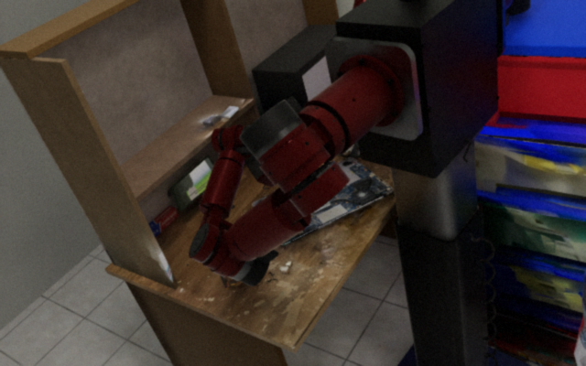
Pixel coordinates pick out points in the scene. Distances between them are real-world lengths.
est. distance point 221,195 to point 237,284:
0.31 m
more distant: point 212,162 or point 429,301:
point 212,162
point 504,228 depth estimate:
1.58 m
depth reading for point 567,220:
1.44 m
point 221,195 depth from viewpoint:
1.10 m
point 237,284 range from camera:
1.32 m
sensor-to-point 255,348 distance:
1.31 m
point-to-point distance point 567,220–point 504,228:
0.18 m
